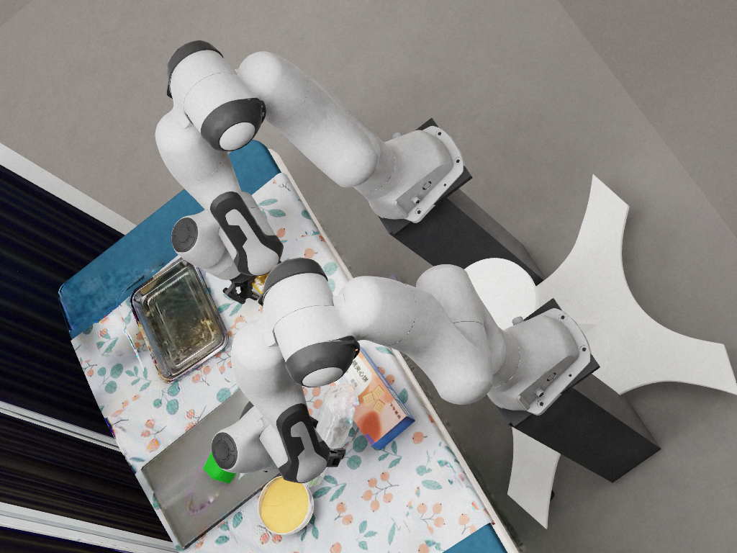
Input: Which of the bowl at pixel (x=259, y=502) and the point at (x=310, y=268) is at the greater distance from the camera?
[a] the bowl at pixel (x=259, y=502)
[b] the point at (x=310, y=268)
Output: a
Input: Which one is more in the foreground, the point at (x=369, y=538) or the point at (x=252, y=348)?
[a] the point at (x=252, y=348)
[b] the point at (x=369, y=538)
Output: a
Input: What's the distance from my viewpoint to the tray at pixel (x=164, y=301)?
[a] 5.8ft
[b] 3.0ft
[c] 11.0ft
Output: c
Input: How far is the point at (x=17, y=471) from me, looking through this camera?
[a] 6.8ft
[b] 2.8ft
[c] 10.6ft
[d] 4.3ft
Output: c
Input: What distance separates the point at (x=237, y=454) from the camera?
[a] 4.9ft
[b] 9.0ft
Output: b
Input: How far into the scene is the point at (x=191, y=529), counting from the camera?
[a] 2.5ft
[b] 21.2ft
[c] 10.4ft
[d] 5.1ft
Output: c
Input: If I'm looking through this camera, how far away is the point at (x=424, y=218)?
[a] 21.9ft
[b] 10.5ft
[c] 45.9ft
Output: b
